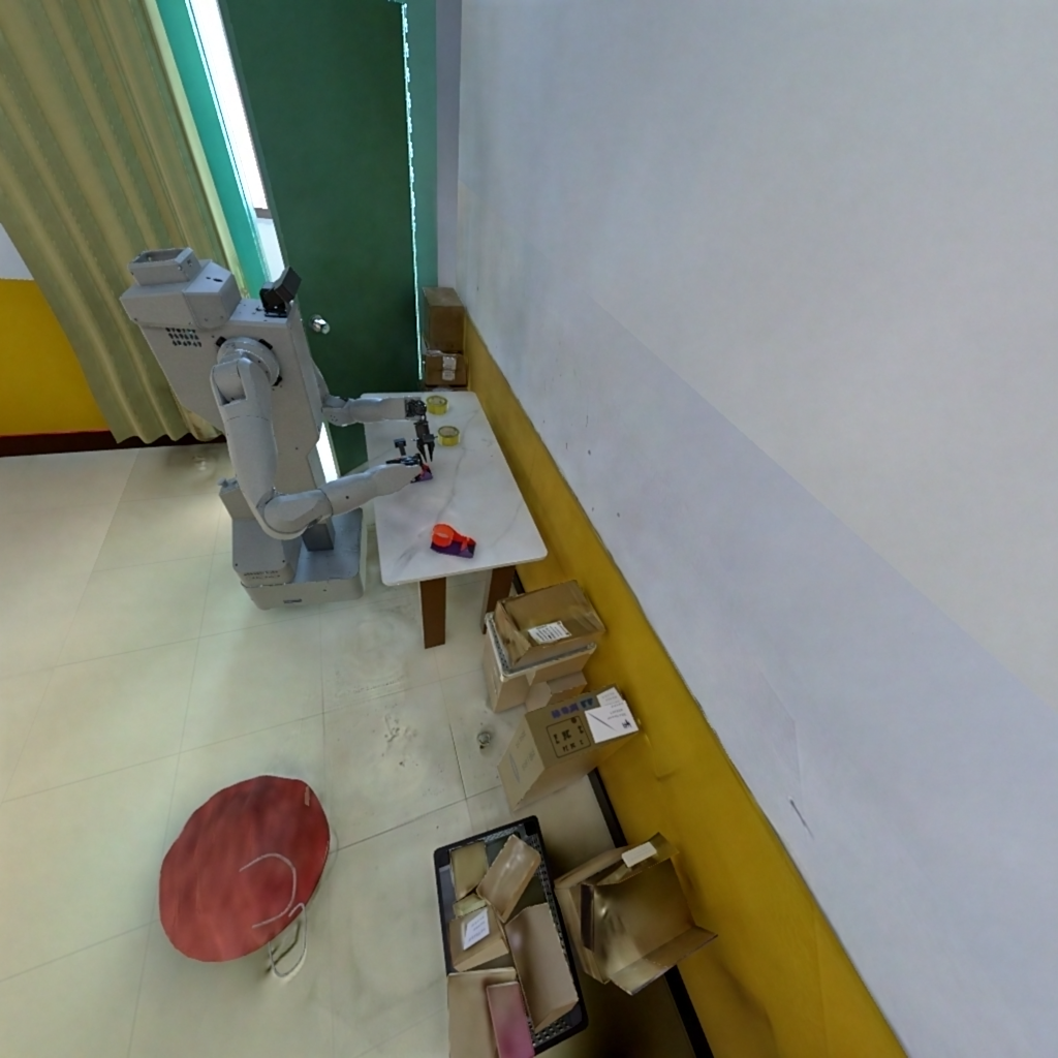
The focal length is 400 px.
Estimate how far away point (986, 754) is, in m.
0.52
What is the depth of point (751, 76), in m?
0.66
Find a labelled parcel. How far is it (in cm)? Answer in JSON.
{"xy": [475, 939], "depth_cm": 108.9}
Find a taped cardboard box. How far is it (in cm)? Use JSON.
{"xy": [546, 622], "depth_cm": 138.4}
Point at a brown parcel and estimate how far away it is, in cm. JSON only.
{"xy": [534, 937], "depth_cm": 112.6}
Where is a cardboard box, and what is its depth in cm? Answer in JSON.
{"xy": [444, 328], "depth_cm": 242.3}
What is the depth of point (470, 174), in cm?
196.2
